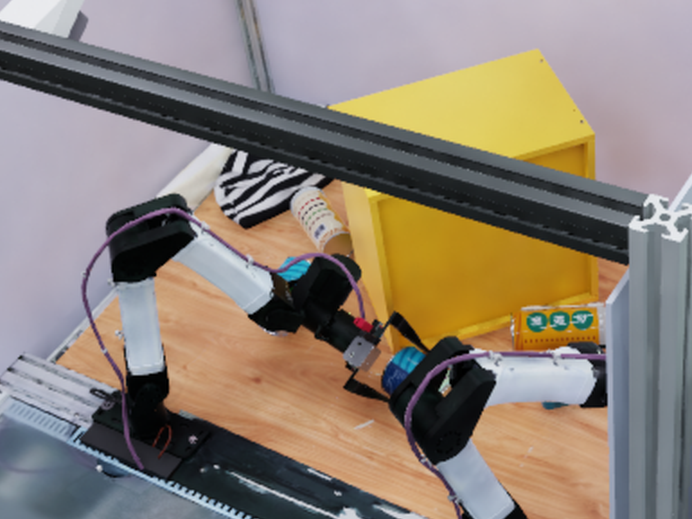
sensor-to-point at column 166, row 424 distance:
7.5 feet
estimated depth of the point at column 337, row 505:
7.1 feet
the point at column 585, row 259 depth (from camera):
7.7 feet
the point at column 33, row 209 or the point at column 338, row 114 farther away:
the point at column 33, row 209
line length the point at column 166, row 424 to the point at column 33, row 209:
1.4 feet
sensor-to-point at column 480, row 234 distance:
7.4 feet
est. distance the point at column 338, row 114 to the point at column 480, row 234:
3.5 feet
the point at column 540, row 439 depth estimate:
7.2 feet
